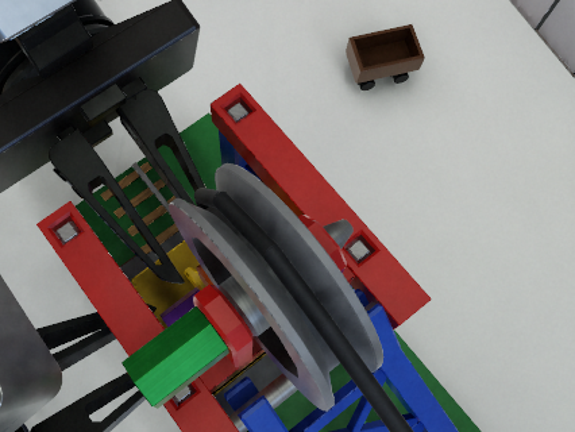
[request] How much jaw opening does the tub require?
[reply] Roughly 2.9 cm.
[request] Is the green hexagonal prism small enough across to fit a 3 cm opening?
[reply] Yes.
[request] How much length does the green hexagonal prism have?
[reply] Roughly 2.4 cm.
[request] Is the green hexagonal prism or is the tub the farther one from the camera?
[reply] The tub.
